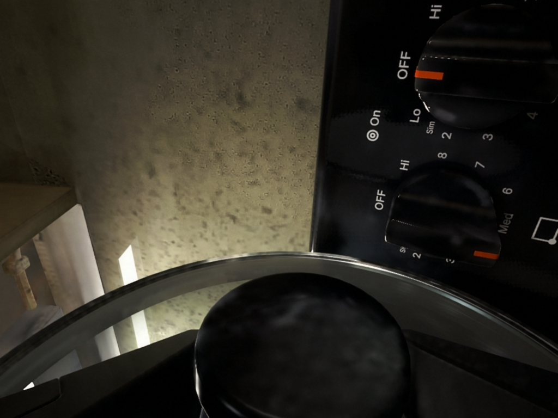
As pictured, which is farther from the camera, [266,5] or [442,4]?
[266,5]

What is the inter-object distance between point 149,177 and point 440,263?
27.3 centimetres

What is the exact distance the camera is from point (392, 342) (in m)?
0.06

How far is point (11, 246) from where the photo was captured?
0.979 ft

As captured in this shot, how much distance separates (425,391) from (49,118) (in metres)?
0.38

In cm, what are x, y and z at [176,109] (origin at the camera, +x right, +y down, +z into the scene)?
(-9.1, -8.9, 32.1)

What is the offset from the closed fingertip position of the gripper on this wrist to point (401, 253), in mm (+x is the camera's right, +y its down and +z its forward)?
(72, -5, 138)

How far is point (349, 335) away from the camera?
6.2 centimetres

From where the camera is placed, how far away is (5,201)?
0.34 metres

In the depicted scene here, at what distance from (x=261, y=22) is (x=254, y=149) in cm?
10.5

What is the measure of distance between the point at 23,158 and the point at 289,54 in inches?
11.15

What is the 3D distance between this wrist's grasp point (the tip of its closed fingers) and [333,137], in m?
0.15

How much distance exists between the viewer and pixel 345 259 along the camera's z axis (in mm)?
166

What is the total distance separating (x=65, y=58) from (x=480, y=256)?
0.35 meters

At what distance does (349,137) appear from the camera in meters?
0.20

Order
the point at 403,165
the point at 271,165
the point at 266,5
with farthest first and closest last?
the point at 271,165 > the point at 266,5 > the point at 403,165

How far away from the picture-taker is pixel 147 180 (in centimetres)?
35.8

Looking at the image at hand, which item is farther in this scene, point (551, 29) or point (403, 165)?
point (403, 165)

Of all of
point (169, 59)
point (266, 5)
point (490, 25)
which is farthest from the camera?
point (169, 59)

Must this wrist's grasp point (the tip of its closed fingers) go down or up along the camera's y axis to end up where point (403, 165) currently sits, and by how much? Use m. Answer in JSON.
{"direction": "up", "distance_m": 0.056}

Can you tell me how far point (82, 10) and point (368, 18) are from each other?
24.4cm

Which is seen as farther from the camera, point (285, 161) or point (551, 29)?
point (285, 161)

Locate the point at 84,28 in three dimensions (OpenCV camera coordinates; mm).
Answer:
(-161, -149, 297)

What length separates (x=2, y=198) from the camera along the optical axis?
1.135 ft

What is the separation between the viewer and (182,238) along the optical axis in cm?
38.8

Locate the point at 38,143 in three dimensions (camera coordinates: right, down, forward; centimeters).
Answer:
(-23.4, -6.4, 35.2)

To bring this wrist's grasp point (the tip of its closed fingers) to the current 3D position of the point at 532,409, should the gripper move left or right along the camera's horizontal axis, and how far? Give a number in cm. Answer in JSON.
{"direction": "right", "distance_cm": 2.5}
